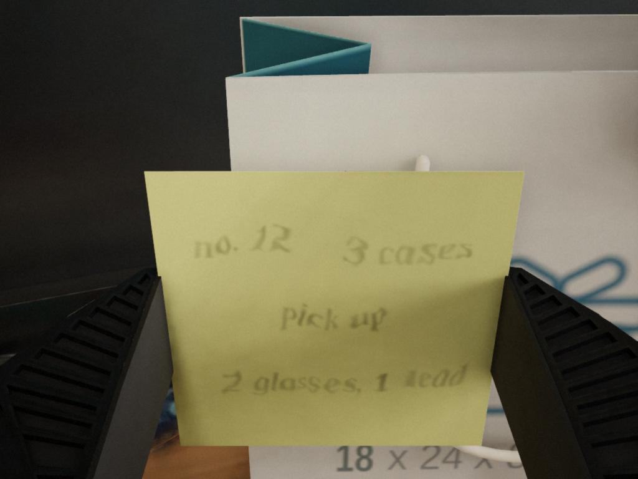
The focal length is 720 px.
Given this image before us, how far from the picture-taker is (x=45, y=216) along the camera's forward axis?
15.19 inches

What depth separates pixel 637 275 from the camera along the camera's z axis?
0.204 metres

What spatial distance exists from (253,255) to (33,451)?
0.191ft

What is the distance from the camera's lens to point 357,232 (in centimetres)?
15.1

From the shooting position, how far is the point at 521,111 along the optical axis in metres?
0.180

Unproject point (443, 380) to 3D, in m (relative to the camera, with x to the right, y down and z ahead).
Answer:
(0.030, 0.034, 0.172)

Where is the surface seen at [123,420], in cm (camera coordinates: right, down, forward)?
(-3.5, 3.2, 12.8)

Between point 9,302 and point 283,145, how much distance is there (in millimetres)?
248

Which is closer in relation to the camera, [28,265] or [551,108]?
[551,108]

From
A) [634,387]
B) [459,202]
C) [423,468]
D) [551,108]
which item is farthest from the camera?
[423,468]

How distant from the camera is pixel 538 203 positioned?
7.58 inches

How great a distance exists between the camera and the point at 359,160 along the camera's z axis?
0.607 ft

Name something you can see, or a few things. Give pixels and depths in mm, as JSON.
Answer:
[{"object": "yellow sticky note", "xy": [280, 356], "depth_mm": 168}]

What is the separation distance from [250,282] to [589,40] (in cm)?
13.0

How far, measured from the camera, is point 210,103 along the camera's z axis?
1.232 feet

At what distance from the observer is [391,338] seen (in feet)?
0.542

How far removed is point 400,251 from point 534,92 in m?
0.058

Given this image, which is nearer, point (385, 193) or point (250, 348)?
point (385, 193)
